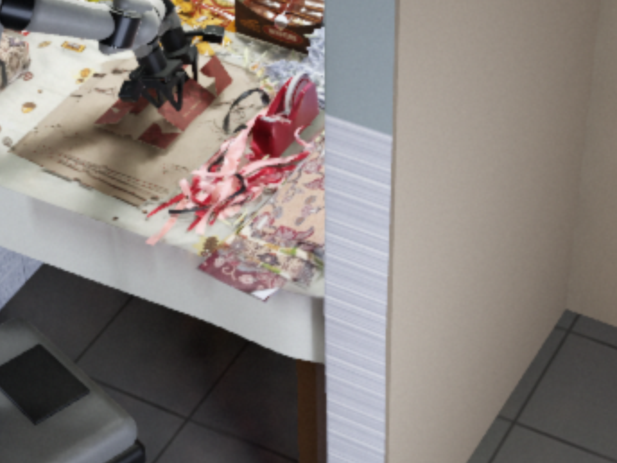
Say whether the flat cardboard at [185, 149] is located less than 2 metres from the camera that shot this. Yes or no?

no

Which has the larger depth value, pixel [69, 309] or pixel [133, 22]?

pixel [69, 309]

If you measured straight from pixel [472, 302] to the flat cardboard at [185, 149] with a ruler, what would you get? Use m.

0.7

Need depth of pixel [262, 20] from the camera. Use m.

3.9

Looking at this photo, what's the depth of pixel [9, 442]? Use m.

3.9

